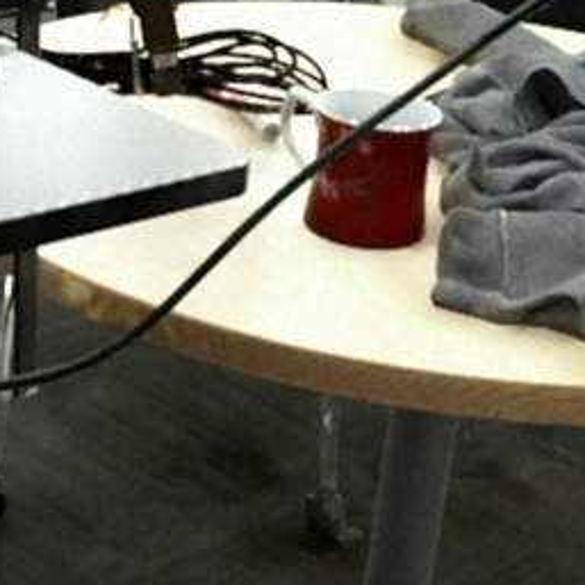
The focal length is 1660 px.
Would you say pixel column 515, row 180 lies more than 0.5 meters from where the camera is?
Yes.
Is pixel column 87, row 151 at a shallower depth than pixel column 201, row 531?
Yes.
Along the viewing direction, how far away is pixel column 208, row 449? No need to be exact. Use a full sentence.
Seen from the camera, pixel column 208, row 449 lies at a depth of 2.4 meters.
What is the depth value of pixel column 124, row 536? No need to be exact. Use a full sentence.
Pixel column 124, row 536 is at a depth of 2.2 meters.
Depth reading at pixel column 71, row 158? No need to be exact. Use a full sentence.
Pixel column 71, row 158 has a depth from the camera of 0.8 meters.
